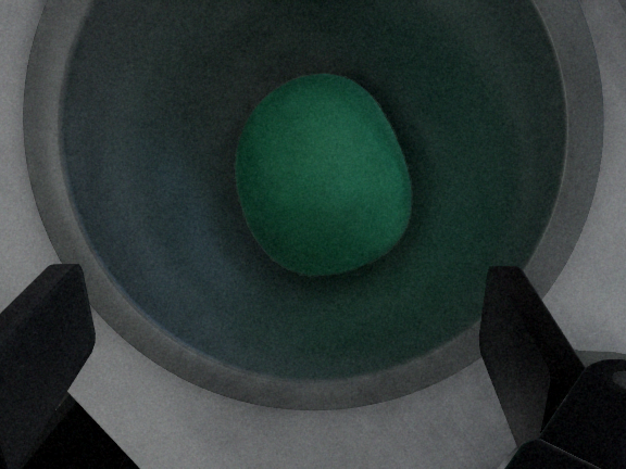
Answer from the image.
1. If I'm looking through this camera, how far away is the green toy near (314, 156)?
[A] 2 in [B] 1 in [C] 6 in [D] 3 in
C
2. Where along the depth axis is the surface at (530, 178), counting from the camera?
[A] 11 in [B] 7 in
B
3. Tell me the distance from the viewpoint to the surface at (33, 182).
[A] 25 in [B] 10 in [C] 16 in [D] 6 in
D
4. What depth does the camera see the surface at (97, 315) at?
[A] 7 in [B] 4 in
A
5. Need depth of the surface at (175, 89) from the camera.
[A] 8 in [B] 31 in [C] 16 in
A
